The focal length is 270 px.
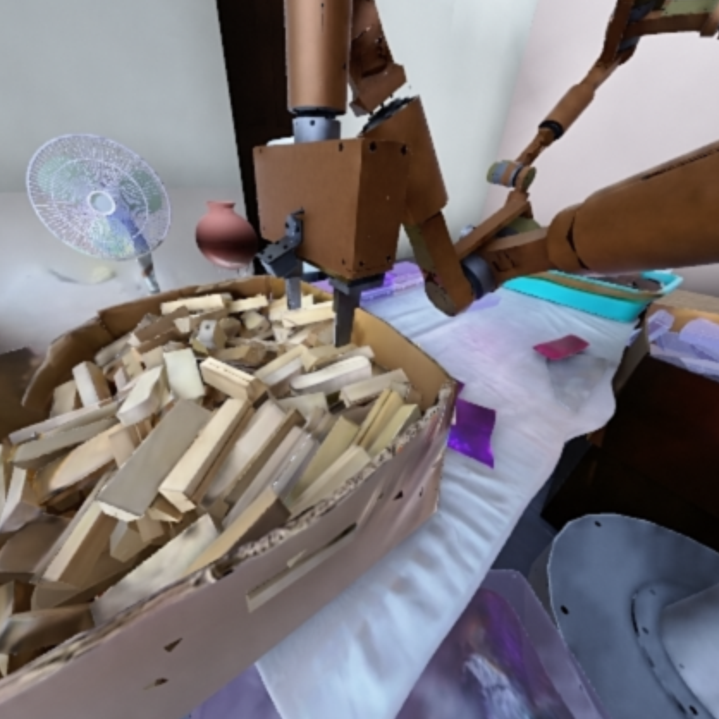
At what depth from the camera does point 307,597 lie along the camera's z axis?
25.5cm

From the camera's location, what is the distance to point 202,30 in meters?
1.039

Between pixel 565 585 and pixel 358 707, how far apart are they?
24.75 inches

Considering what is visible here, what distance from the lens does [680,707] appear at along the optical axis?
0.580m

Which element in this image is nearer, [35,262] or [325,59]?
[325,59]

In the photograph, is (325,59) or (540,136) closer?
(325,59)

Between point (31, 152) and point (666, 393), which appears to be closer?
point (666, 393)

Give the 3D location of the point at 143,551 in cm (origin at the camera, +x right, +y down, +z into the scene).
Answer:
(-18.2, 15.3, 22.4)

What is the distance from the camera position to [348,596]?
0.306 m

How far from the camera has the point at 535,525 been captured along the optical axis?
114.0 cm

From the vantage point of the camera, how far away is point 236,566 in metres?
0.163

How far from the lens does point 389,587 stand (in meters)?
0.316

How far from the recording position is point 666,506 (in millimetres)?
852

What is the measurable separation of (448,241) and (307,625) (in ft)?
1.337

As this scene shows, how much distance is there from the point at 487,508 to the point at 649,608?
0.558 meters

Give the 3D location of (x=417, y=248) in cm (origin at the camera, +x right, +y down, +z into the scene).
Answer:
(6.1, -13.6, 30.9)

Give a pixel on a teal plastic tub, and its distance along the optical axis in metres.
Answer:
[583,296], 0.904 metres

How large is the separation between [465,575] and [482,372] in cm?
39.6
